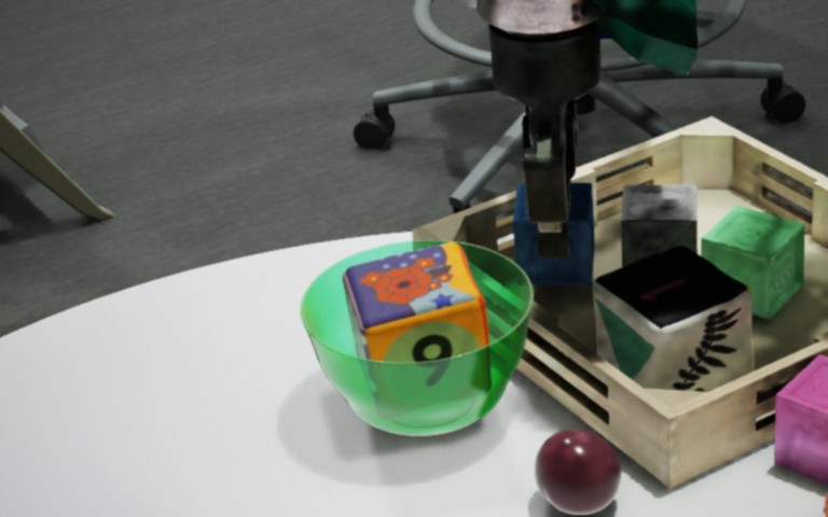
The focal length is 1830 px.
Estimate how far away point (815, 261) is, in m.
1.348
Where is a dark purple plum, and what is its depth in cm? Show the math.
Pixel: (573, 459)
Endpoints: (534, 471), (620, 471)
Size in the image = 620 − 534 = 86 px
Physical size ≈ 5.2 cm
Depth = focal length × physical size / size in the image = 1830 × 5.2 / 86 = 110.7 cm
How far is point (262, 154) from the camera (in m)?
3.213
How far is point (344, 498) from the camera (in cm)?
115.8
